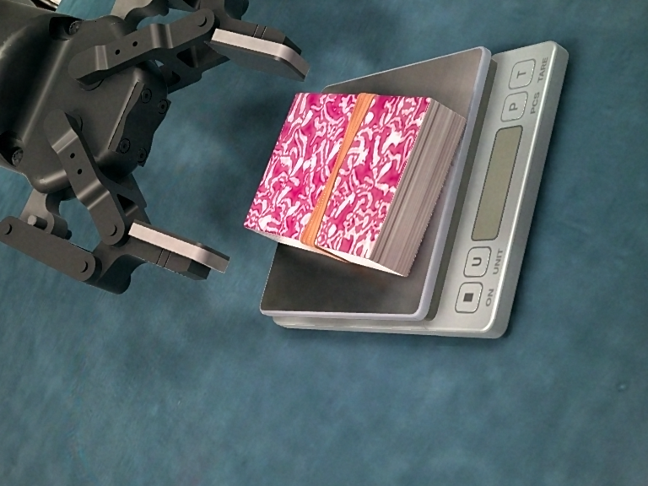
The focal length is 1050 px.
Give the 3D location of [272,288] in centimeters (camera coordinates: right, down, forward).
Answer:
(-2.1, 1.9, 42.3)

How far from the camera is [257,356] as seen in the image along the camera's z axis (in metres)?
0.450

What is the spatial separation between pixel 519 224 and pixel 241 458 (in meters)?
0.162

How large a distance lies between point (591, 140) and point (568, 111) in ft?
0.058

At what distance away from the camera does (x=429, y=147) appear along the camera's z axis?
14.08 inches

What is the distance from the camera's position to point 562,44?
0.372 metres

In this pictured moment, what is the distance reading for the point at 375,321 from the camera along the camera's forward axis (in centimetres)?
38.1

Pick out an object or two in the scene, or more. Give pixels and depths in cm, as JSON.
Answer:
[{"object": "digital scale", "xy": [456, 272], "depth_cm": 35.6}, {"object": "pink card pack", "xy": [391, 181], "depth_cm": 35.5}]

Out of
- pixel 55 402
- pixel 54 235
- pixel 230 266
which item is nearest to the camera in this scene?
pixel 54 235

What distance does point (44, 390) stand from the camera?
0.609 m

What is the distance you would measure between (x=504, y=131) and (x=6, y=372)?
1.369ft

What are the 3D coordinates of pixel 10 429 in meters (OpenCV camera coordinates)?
(-0.187, 0.111, 0.627)

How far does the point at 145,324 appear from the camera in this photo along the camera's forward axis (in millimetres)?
541

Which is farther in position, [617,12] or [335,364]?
[335,364]

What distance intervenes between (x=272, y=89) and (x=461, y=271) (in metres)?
0.205

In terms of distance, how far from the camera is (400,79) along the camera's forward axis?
0.407 meters

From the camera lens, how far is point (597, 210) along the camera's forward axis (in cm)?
33.1

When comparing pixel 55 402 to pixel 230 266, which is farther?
pixel 55 402
